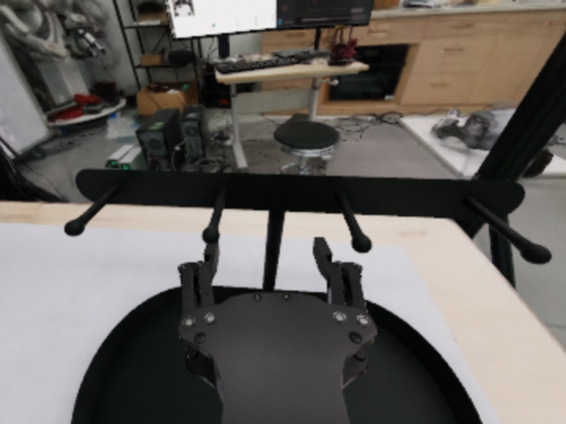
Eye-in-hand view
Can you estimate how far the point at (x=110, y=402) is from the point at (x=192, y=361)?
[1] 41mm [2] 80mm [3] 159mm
[3]
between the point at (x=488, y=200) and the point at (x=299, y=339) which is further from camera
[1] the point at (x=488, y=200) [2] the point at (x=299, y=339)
[1]
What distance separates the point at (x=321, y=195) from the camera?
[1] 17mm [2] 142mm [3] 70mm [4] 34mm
[2]
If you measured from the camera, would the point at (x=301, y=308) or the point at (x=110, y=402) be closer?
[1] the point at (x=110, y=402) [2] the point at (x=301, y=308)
[2]
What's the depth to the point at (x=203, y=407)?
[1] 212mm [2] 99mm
[1]
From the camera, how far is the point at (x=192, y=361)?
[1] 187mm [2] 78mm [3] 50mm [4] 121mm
[4]
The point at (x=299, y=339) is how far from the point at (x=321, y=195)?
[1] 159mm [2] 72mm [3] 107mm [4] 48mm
[2]
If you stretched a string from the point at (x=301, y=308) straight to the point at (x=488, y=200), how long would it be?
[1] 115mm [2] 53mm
[1]
